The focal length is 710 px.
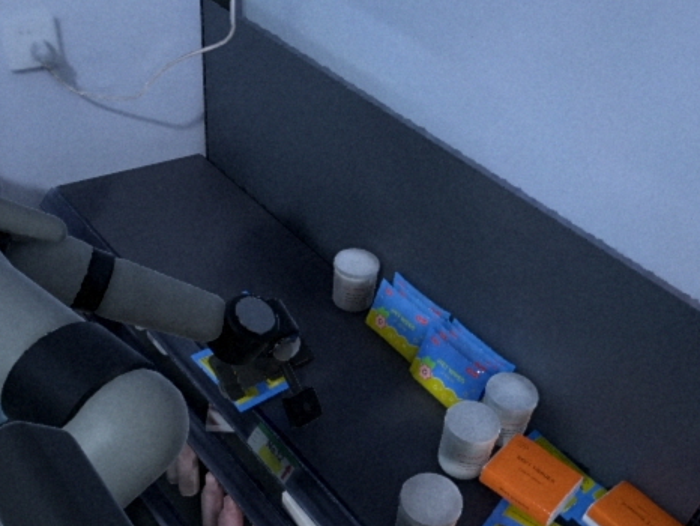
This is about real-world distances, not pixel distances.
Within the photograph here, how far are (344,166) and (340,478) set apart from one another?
0.520 metres

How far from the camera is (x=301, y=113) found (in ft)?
4.102

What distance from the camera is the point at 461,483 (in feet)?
3.079

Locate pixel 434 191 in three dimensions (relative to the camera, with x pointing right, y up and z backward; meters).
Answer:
(0.126, 0.105, -1.036)

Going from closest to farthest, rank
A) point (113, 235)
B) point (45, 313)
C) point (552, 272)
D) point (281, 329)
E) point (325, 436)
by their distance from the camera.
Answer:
point (45, 313)
point (281, 329)
point (552, 272)
point (325, 436)
point (113, 235)

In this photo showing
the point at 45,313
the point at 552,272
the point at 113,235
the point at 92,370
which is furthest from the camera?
the point at 113,235

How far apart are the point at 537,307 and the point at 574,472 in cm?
22.8

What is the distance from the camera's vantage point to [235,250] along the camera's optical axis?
1316 mm

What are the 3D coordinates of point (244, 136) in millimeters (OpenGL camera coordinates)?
(-204, 248, -1435)

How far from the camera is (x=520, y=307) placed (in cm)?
96.7

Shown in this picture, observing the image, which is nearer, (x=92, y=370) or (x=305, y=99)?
(x=92, y=370)

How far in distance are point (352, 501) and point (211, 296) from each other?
1.108ft

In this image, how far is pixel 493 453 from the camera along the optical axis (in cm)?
98.4

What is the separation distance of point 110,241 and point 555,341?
800mm

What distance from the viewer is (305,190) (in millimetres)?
1318

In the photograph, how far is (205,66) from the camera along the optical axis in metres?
1.474

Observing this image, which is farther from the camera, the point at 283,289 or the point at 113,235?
the point at 113,235

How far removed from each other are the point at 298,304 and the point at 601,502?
1.927 ft

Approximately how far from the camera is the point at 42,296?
1.825 feet

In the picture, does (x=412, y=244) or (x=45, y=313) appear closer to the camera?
(x=45, y=313)

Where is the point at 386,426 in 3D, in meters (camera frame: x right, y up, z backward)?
(0.054, -0.235, -1.010)

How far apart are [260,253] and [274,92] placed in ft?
0.945

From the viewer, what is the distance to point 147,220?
1366 millimetres
